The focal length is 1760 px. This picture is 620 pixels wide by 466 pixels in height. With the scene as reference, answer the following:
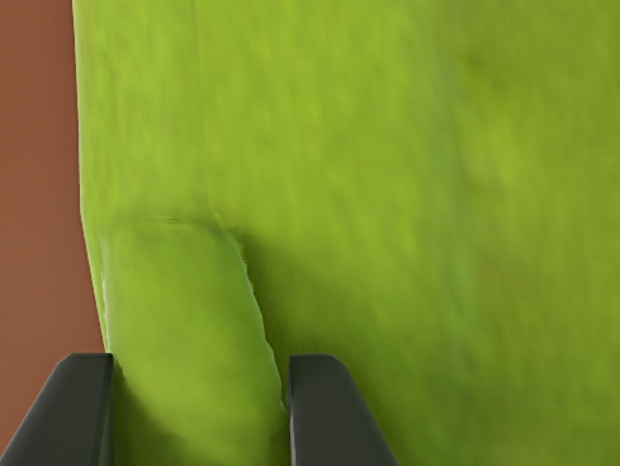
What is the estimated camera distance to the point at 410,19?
0.106 m

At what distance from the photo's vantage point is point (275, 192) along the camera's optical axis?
108mm

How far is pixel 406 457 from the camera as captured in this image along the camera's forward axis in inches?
4.39

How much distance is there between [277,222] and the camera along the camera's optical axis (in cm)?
10.9

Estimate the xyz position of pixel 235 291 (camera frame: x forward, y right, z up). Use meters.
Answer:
(0.103, -0.004, -0.003)

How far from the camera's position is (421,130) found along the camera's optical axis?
107 mm

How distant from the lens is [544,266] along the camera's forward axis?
11.1 cm

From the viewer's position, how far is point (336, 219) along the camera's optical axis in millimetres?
109

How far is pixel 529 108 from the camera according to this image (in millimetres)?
108

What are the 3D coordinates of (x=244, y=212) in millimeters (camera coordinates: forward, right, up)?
(108, -4, 1)

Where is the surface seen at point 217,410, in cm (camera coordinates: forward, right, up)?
(9.8, -0.5, -1.0)

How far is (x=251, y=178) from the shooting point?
0.355 ft
